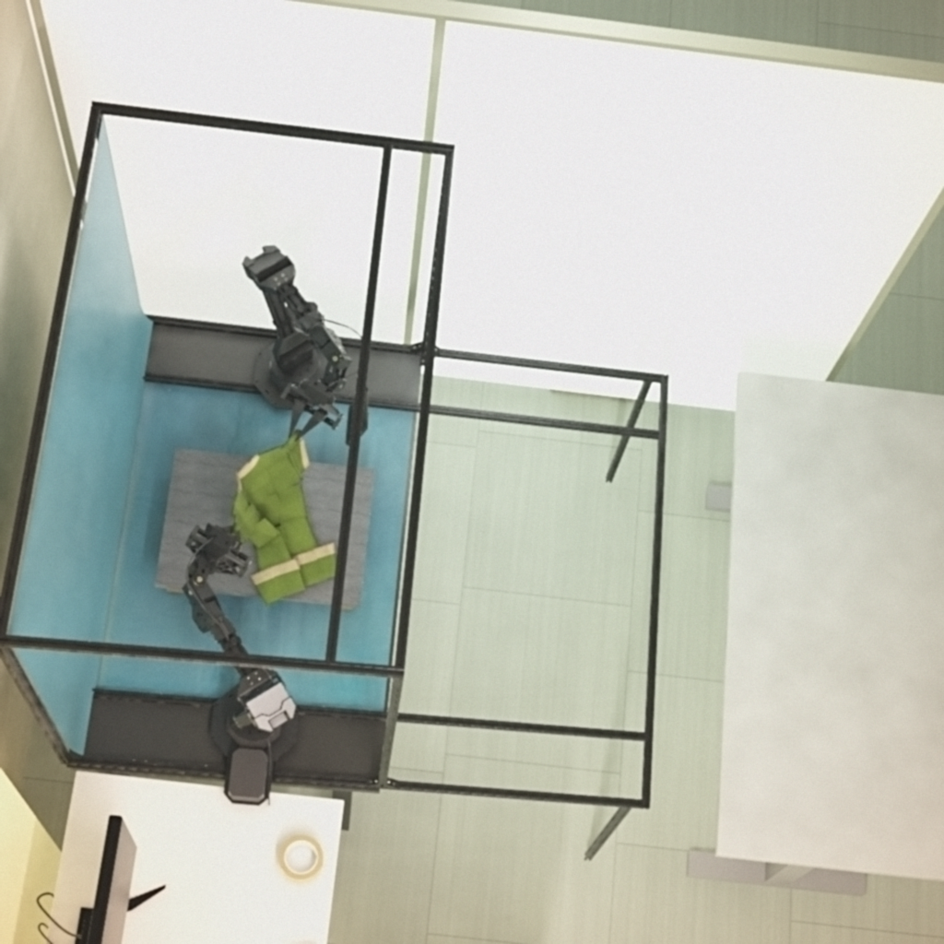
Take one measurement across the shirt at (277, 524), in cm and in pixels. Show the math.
Physical size: about 35.4 cm
Opposite edges: (257, 453), (297, 591)
Size in the image = sqrt((297 - 257)^2 + (591 - 453)^2) = 144 px
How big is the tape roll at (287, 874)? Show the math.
Physical size: about 10.9 cm
Opposite edges: (300, 835), (300, 882)
Size in the image = 882 - 835 = 47 px
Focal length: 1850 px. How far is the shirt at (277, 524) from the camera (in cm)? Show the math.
Depth = focal length * physical size / size in the image = 1850 * 35.4 / 144 = 454.8 cm
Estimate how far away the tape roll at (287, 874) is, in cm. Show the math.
Depth = focal length * physical size / size in the image = 1850 * 10.9 / 47 = 429.0 cm
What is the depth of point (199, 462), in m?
4.611
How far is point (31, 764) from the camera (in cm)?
514.2
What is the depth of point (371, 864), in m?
5.113
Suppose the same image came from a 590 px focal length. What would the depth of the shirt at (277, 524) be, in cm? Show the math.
Depth = focal length * physical size / size in the image = 590 * 35.4 / 144 = 145.0 cm
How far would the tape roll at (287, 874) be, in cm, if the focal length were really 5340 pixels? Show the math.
Depth = focal length * physical size / size in the image = 5340 * 10.9 / 47 = 1238.4 cm
